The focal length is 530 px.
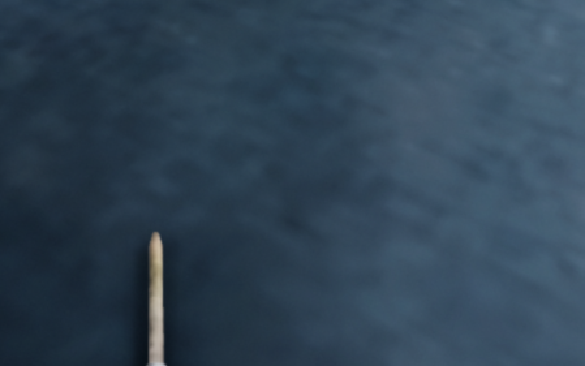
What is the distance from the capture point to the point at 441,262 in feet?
0.661

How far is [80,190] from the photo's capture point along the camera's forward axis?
0.185 meters

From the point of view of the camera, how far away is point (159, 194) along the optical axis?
0.192 metres

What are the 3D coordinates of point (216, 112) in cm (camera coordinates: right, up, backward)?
(-3.3, 2.9, -22.4)

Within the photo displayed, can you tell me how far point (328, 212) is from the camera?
20.4cm

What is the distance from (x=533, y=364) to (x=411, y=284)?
0.133ft

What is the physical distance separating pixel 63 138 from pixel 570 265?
189mm

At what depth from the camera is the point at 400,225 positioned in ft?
0.681

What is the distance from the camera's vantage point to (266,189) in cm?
20.5

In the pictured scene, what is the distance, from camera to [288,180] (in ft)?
0.688

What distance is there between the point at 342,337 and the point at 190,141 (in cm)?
9.4

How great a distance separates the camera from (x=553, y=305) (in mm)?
200

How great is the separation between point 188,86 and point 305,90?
51mm

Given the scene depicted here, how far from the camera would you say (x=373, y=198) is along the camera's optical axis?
0.213 metres

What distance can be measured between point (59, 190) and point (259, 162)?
79 mm

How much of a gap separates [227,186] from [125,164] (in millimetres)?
40

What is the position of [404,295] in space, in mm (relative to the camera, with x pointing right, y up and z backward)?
(34, -38, -190)

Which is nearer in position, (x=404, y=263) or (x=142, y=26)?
(x=404, y=263)

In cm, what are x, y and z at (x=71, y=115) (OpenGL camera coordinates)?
(-9.2, 2.9, -20.7)
